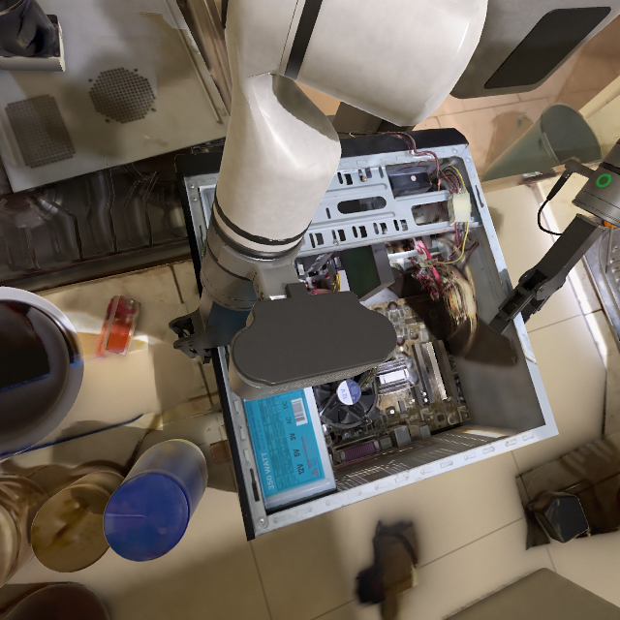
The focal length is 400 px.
Figure out whether point x=174, y=329 or the black box at x=565, y=520 is nearer the camera. -> point x=174, y=329
Tell me the distance from the viewpoint to the red lighter at x=122, y=336. I need it in millimetres. -> 535
What's the camera's distance to point x=27, y=411? I need it in millimetres. -> 502
In this picture, how far from the camera is the blue cylindrical container at x=181, y=462? I need it in millimetres. -> 402
